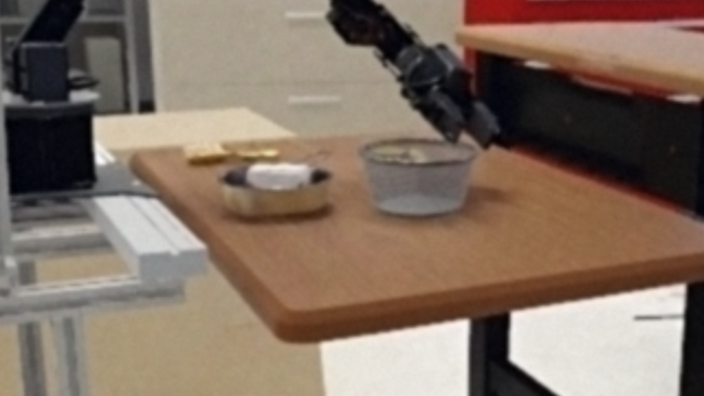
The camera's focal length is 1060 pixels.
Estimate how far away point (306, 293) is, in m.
0.749
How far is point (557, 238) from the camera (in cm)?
89.4
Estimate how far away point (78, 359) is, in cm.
73.3
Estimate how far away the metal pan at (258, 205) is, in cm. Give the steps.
Actual size: about 9.2 cm
Edges: (224, 195), (327, 185)
Size in pixels = sqrt((327 - 224)^2 + (195 - 185)^2) = 103 px
Depth = focal length * actual size / size in pixels = 1060 * 9.2 / 103 = 94.7 cm
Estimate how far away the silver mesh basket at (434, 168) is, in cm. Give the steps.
Actual size: about 9.4 cm
Edges: (365, 178), (470, 178)
Size in pixels = 470 - 365 = 105 px
Depth = focal length * actual size / size in pixels = 1060 * 9.4 / 105 = 94.9 cm
